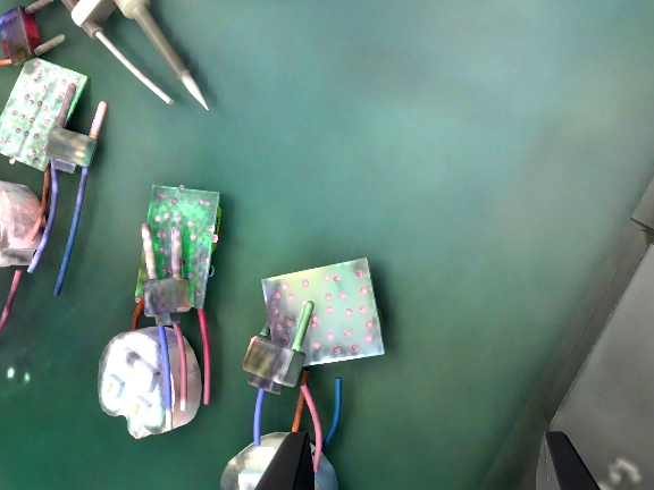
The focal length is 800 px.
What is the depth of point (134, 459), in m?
0.34
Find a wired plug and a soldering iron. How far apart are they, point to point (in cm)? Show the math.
Wired plug: pixel (22, 32), depth ≈ 35.5 cm
Soldering iron: pixel (91, 20), depth ≈ 32.9 cm
Difference in the image plane ≈ 4.1 cm
Depth difference = 35.5 − 32.9 = 2.6 cm
Straight-line distance = √(difference in the image plane² + depth difference²) = √(4.1² + 2.6²) = 4.9 cm
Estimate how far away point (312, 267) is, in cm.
30.6
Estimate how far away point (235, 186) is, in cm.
32.0
